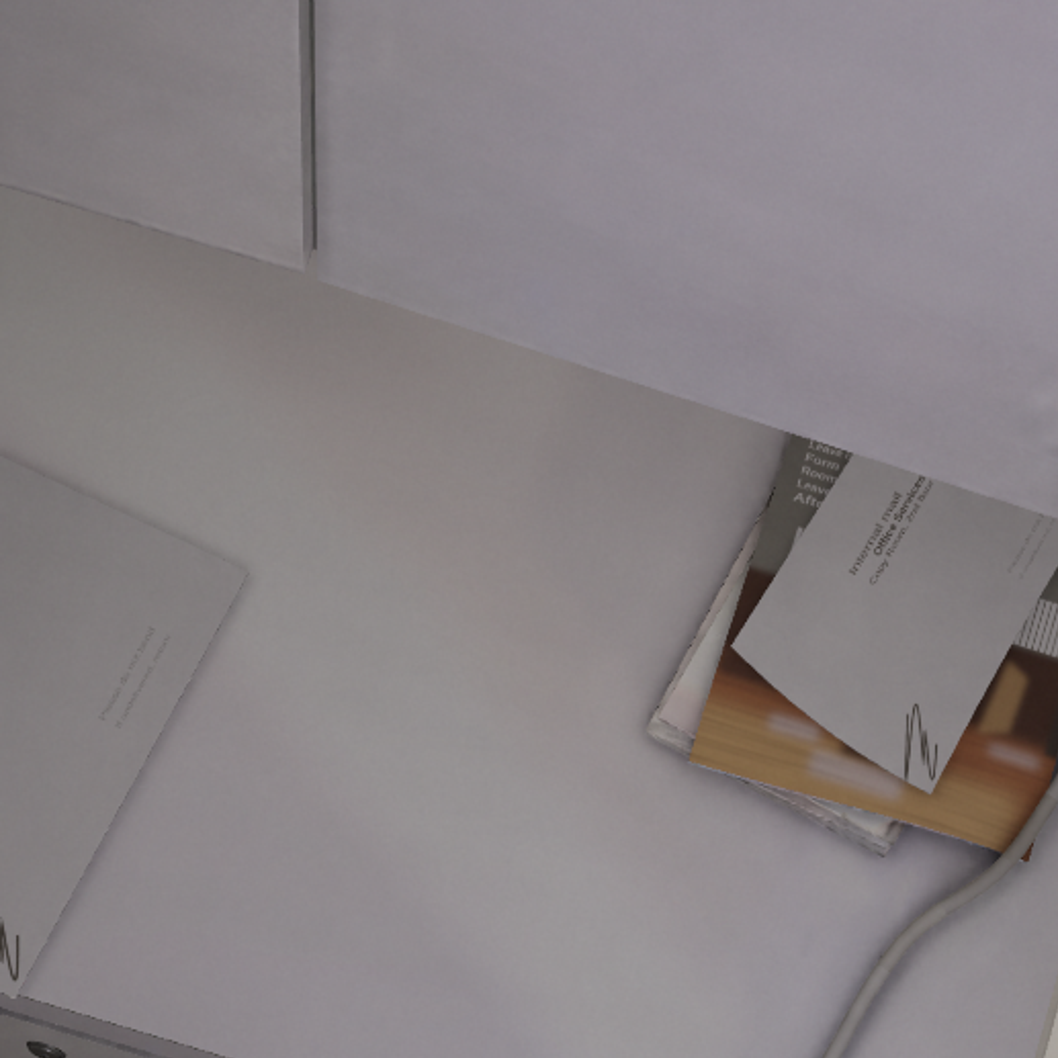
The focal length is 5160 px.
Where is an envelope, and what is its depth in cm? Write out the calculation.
Pixel: (930, 576)
Edges: (796, 542), (1002, 659)
Size in pixels = sqrt((1002 - 796)**2 + (659 - 542)**2) = 237 px
Real size ~ 14.3 cm
Depth = focal length * real size / size in pixels = 5160 * 14.3 / 237 = 311.3 cm
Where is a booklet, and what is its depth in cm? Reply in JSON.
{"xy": [680, 739], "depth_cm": 307.5}
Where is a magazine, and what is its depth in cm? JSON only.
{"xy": [1040, 666], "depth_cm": 309.1}
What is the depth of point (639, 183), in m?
2.44
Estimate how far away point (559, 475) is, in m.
3.14
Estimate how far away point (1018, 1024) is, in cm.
303.3
